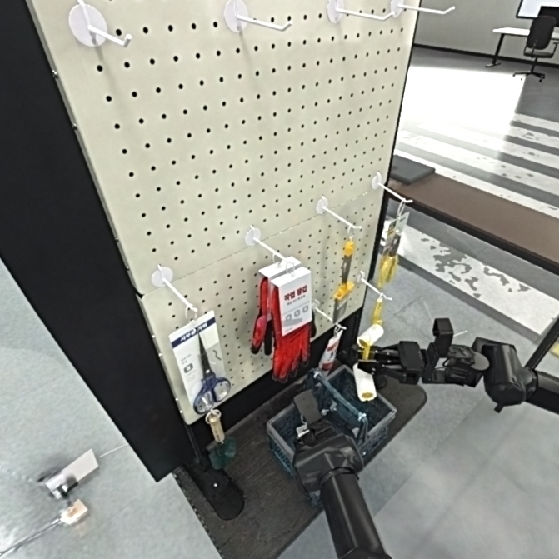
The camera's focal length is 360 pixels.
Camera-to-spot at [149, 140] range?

~18.0 in.

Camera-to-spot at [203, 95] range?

~18.6 in.

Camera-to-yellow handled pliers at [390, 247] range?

~33.1 in.

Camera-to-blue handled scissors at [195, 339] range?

~22.3 in.

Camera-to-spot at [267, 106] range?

~21.3 in.

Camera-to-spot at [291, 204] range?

~26.7 in.

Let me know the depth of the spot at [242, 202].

~23.7 in.

